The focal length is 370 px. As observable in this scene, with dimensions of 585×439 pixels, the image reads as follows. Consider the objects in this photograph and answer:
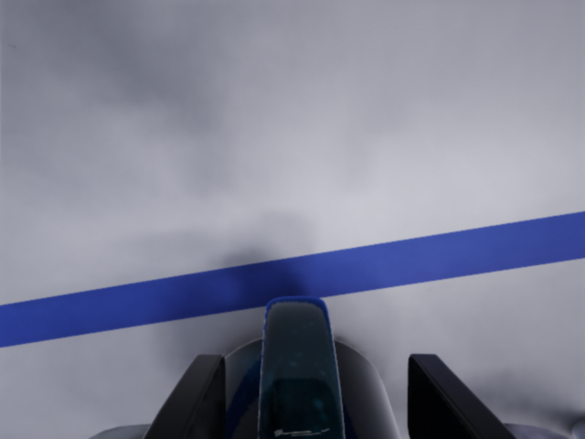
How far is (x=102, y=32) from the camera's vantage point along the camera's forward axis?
0.422 ft

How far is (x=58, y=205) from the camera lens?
155mm

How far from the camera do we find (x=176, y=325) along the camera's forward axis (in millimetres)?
180

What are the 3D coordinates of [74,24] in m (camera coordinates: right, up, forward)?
(-0.075, 0.067, 0.128)

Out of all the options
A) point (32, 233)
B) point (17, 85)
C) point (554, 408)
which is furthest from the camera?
point (554, 408)

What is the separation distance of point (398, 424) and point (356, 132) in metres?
0.169

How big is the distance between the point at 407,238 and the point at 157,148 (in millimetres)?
111

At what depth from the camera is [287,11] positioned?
0.127 metres

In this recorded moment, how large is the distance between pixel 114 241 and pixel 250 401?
89 millimetres

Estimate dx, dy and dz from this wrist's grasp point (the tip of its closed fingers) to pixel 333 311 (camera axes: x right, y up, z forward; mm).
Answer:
(13, 0, 81)

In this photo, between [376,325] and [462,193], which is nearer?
[462,193]

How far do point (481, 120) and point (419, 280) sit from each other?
74mm

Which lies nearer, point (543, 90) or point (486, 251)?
point (543, 90)

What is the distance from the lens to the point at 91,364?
0.624 ft

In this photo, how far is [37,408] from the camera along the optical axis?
0.664 feet

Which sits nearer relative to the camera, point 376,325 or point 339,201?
point 339,201

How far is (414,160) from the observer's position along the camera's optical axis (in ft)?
0.486

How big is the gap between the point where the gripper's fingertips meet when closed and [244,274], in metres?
0.080

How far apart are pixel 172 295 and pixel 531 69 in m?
0.174

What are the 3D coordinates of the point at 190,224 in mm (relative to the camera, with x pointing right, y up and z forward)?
(-44, -2, 159)

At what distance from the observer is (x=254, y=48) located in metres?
0.131

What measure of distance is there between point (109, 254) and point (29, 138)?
5.5 centimetres

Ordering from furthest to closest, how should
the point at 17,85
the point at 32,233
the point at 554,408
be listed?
the point at 554,408
the point at 32,233
the point at 17,85

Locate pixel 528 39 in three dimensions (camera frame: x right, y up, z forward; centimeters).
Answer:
(8.4, 6.4, 13.1)

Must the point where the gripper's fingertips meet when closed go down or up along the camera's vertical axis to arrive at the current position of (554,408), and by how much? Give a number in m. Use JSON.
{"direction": "down", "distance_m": 0.061}

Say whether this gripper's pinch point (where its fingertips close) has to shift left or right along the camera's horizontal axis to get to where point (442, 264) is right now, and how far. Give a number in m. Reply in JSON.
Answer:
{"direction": "right", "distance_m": 0.062}

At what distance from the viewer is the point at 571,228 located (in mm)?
161
